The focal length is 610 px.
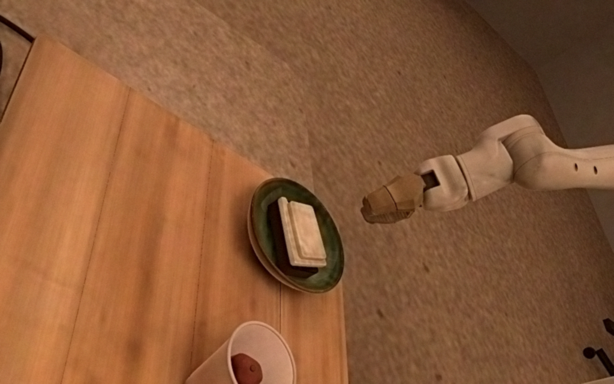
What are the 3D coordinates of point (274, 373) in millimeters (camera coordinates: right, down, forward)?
(-40, 221, 742)

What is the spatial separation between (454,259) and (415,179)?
1.661 meters

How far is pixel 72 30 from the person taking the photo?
1.555 metres

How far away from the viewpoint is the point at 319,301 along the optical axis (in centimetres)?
102.4

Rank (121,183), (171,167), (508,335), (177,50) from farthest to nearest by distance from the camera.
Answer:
(508,335)
(177,50)
(171,167)
(121,183)

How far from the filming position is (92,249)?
750 millimetres

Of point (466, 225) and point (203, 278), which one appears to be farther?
point (466, 225)

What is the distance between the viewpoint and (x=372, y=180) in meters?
2.339

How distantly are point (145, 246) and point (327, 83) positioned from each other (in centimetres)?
174.6

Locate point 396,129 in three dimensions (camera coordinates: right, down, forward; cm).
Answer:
(40.2, -28.1, 273.7)

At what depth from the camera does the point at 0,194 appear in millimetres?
696

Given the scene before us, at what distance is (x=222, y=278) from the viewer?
34.86 inches

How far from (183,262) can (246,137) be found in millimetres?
1066

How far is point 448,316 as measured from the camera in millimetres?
2269

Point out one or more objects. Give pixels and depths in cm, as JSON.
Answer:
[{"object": "off-white stepped block", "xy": [300, 218], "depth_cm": 97.3}]

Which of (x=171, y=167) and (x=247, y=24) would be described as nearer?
(x=171, y=167)

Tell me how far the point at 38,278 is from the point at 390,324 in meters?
1.446

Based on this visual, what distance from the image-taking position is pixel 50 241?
2.344 ft
